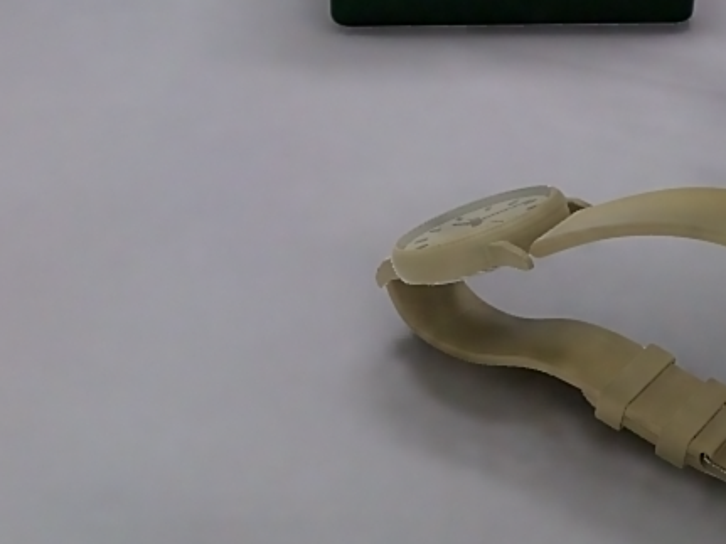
Estimate the distance between the camera and point column 285, row 543.
Options: 32.8 centimeters | 57.1 centimeters | 10.9 centimeters | 18.9 centimeters
-> 18.9 centimeters
Camera-wise, point column 662, row 83 or point column 634, row 216, which is closer?
Options: point column 634, row 216 | point column 662, row 83
-> point column 634, row 216
Point column 290, row 329 closer than 14 centimeters to the lens?
Options: No | Yes
-> No
